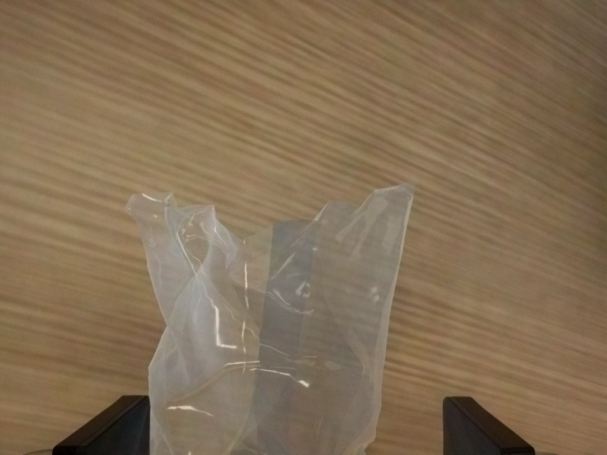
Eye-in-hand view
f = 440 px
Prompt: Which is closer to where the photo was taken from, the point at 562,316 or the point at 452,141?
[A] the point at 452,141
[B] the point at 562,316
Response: [A] the point at 452,141

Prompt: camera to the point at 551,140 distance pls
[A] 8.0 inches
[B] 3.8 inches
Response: [A] 8.0 inches

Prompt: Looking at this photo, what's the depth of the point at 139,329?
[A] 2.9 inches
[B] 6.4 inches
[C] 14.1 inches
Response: [B] 6.4 inches

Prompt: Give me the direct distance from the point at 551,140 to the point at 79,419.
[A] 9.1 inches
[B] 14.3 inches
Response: [A] 9.1 inches

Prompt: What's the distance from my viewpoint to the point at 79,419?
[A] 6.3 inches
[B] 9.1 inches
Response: [A] 6.3 inches

